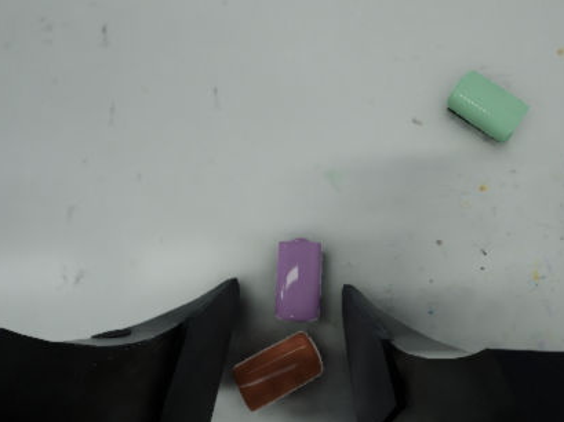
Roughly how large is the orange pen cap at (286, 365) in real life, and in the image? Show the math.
True span ≈ 4.1 cm
Endpoints: (240, 391), (317, 349)
Apparent span = √((317 - 240)² + (391 - 349)²) = 88 px
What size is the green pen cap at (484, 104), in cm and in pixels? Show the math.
True span ≈ 4.1 cm
Endpoints: (454, 85), (516, 125)
Apparent span = √((516 - 454)² + (125 - 85)²) = 74 px
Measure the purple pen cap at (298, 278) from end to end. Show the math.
True span ≈ 4.2 cm
Endpoints: (297, 322), (300, 238)
Apparent span = √((300 - 297)² + (322 - 238)²) = 84 px
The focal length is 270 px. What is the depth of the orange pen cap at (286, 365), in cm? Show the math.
Distance from the camera = focal length × true span / apparent span = 270 × 4.1 / 88 = 12.6 cm
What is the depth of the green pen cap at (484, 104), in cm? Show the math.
Distance from the camera = focal length × true span / apparent span = 270 × 4.1 / 74 = 15.0 cm
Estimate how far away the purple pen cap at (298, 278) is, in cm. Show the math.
Distance from the camera = focal length × true span / apparent span = 270 × 4.2 / 84 = 13.5 cm
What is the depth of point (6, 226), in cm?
16.0
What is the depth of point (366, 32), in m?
0.181
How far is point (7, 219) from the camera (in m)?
0.161
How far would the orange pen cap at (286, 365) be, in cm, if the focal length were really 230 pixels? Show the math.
Distance from the camera = focal length × true span / apparent span = 230 × 4.1 / 88 = 10.7 cm
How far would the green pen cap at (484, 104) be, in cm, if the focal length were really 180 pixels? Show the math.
Distance from the camera = focal length × true span / apparent span = 180 × 4.1 / 74 = 10.0 cm
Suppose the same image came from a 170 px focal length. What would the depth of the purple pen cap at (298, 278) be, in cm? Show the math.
Distance from the camera = focal length × true span / apparent span = 170 × 4.2 / 84 = 8.5 cm
